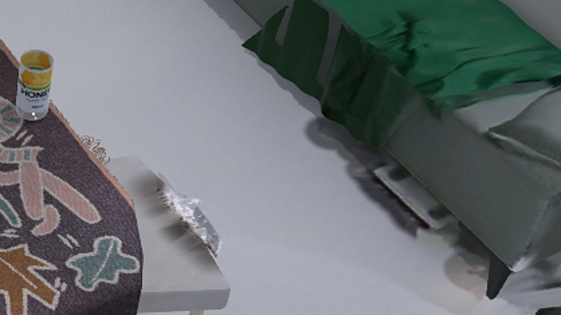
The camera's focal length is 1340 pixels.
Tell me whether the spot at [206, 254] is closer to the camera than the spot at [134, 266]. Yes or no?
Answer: no
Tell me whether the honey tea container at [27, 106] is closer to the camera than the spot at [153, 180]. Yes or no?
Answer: yes
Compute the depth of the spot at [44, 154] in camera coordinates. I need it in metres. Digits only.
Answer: 2.36
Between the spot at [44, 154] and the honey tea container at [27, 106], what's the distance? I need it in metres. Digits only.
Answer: 0.10
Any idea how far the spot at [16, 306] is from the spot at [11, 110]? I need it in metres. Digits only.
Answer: 0.46
